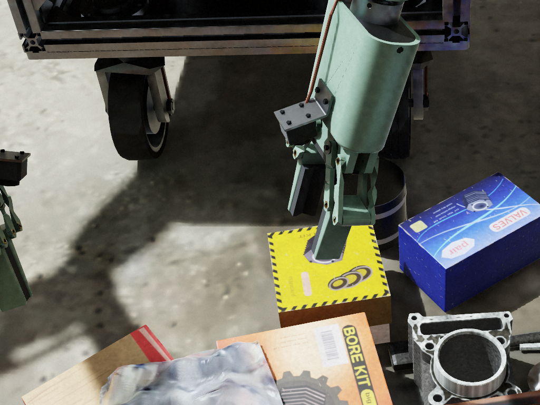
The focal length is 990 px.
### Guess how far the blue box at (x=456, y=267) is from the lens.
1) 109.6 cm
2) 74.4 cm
1)

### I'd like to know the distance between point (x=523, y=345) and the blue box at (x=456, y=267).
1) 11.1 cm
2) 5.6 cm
1)

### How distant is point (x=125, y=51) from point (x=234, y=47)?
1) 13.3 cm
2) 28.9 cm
1)

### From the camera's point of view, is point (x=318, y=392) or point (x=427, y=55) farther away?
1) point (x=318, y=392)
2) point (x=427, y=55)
2)

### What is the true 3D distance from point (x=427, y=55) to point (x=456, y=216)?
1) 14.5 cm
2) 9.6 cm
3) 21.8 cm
3)

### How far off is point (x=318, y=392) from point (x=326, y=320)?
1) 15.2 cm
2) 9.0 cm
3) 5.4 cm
2)

